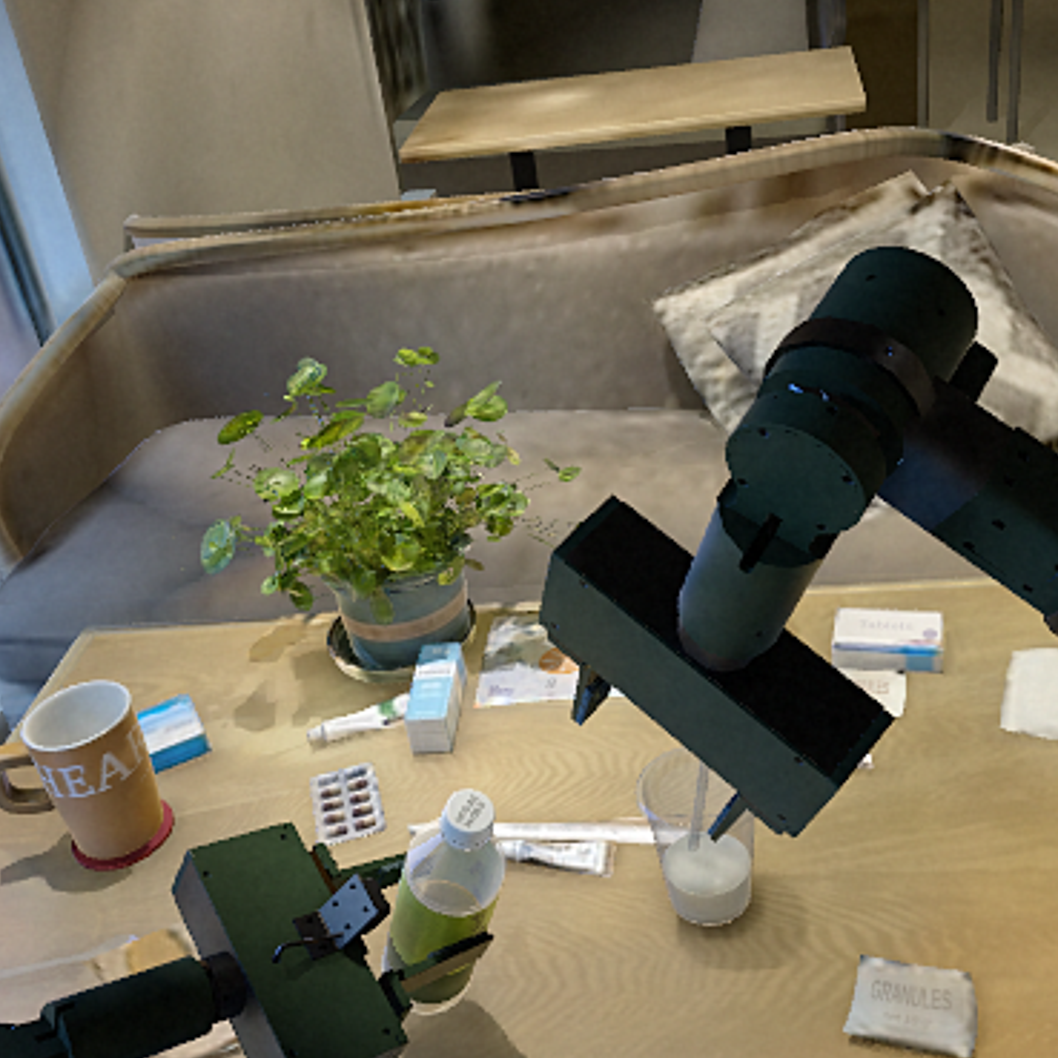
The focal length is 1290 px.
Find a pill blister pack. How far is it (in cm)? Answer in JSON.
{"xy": [342, 821], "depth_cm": 109.5}
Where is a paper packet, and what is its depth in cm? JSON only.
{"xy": [881, 993], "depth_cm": 86.7}
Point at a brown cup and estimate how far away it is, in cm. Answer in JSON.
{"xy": [121, 798], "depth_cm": 106.1}
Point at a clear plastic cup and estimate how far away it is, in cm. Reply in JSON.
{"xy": [706, 873], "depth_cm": 90.8}
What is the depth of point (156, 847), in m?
1.096
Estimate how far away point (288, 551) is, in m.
1.184
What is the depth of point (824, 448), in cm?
40.7
